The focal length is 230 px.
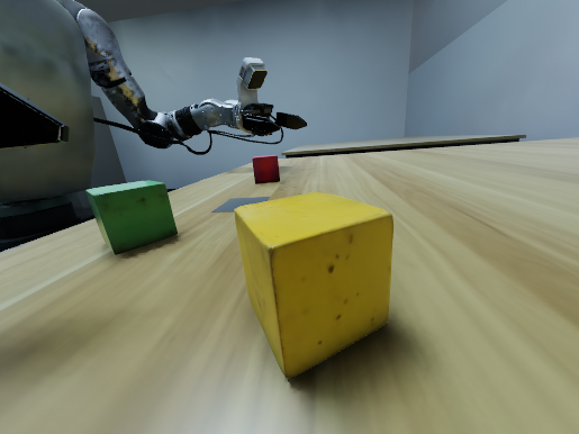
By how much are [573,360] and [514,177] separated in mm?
288

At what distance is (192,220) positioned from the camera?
0.204 m

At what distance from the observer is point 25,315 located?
0.099m

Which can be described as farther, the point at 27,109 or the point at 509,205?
the point at 509,205

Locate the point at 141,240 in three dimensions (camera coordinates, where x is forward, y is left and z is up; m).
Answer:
(0.156, 0.100, -0.015)

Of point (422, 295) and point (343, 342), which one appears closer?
point (343, 342)

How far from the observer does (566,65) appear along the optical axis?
3.984ft

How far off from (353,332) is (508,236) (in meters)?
0.122

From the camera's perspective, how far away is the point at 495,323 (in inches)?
2.83

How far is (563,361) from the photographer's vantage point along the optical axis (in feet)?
0.192

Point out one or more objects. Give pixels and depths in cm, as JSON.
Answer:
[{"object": "green block", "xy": [143, 216], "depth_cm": 15.5}, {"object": "yellow block", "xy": [298, 270], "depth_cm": 5.3}, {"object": "red block", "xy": [268, 173], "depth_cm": 35.1}]

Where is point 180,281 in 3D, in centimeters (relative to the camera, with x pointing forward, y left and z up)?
(11.2, 5.3, -3.1)

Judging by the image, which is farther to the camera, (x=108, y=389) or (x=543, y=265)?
(x=543, y=265)

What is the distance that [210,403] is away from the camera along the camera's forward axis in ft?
0.191

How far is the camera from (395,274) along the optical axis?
0.332ft

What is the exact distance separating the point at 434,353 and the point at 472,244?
0.084m

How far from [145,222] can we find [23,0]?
1.225 feet

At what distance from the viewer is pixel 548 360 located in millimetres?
59
